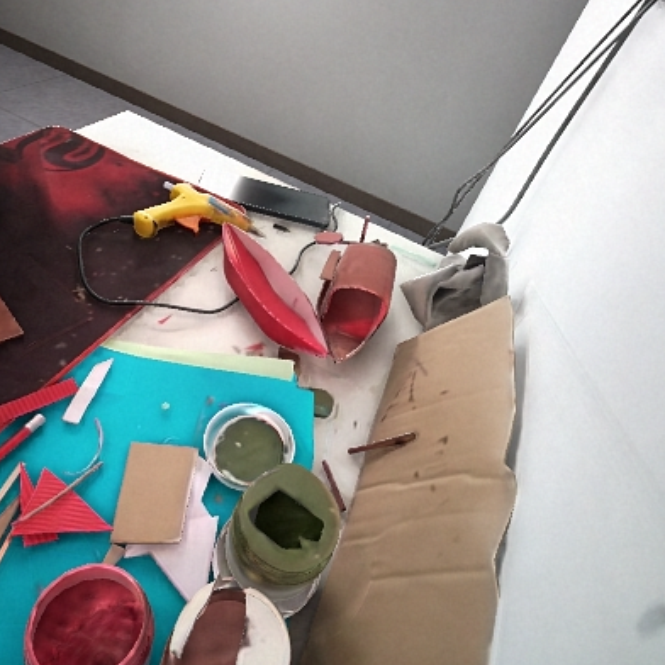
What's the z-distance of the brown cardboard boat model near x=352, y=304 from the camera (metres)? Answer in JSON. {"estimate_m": 0.557}
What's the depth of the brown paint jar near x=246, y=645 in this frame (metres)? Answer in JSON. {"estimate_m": 0.249}
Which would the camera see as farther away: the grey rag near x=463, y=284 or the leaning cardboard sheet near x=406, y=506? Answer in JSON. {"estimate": "grey rag"}
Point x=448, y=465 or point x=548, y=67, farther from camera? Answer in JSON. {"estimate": "point x=548, y=67"}
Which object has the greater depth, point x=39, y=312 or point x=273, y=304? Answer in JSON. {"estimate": "point x=273, y=304"}
